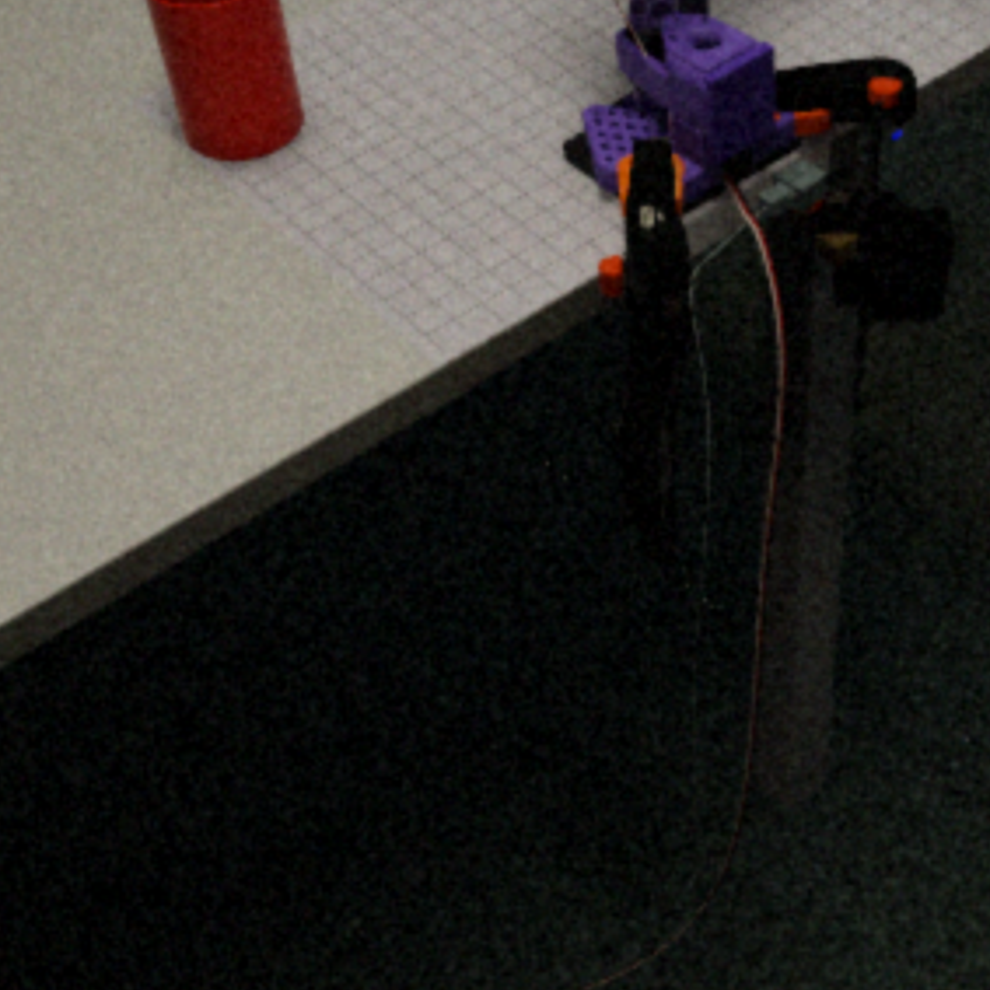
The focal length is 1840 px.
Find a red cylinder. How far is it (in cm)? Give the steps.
Location: (229, 15)
Edge pixels: (165, 63), (286, 32)
Span in the image = √((286 - 165)² + (63 - 32)²) = 125 px
Physical span ≈ 6.4 cm
Distance from the camera = focal length × physical span / span in the image = 1840 × 6.4 / 125 = 94.2 cm
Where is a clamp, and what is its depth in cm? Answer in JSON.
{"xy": [645, 435], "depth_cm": 90.8}
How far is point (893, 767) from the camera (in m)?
1.601
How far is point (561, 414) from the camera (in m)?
1.897
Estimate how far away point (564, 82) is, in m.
1.022
